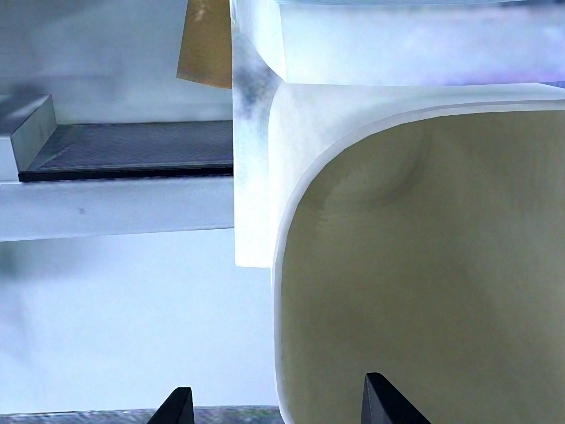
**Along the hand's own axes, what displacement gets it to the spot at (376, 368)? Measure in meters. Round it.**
right by 0.04 m, then down by 0.05 m, then forward by 0.06 m

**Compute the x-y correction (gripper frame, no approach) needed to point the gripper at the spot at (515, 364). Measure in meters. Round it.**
right by 0.08 m, then down by 0.04 m

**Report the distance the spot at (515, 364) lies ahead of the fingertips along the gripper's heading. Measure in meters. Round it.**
approx. 0.06 m

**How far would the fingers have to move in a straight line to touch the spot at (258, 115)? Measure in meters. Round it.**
approx. 0.18 m

